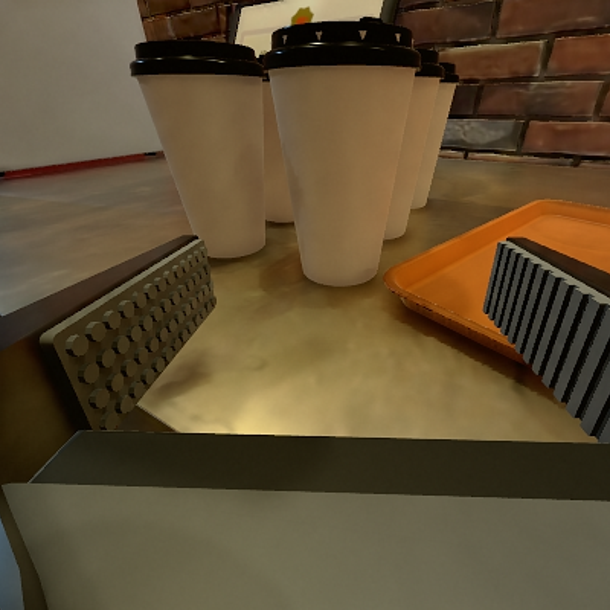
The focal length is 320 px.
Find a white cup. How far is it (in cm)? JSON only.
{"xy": [324, 171], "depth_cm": 18.6}
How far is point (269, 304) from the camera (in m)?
0.215
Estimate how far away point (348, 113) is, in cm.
16.6
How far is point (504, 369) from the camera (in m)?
0.161
